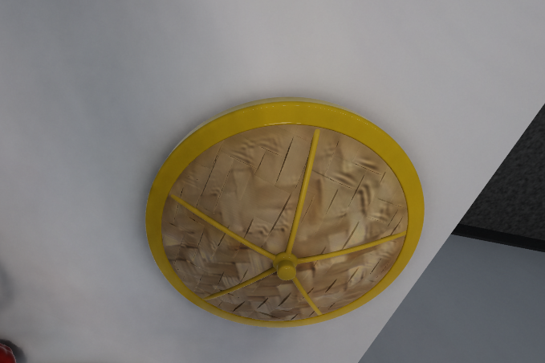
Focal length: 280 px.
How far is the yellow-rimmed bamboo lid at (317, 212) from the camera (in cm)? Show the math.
Actual span ≈ 20.9 cm
Endpoints: (145, 212), (424, 212)
Span in pixels = 424 − 145 = 279 px
Depth = focal length × actual span / span in pixels = 280 × 20.9 / 279 = 21.0 cm
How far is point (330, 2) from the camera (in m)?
0.161
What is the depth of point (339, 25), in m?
0.167
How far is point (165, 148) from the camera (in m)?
0.206
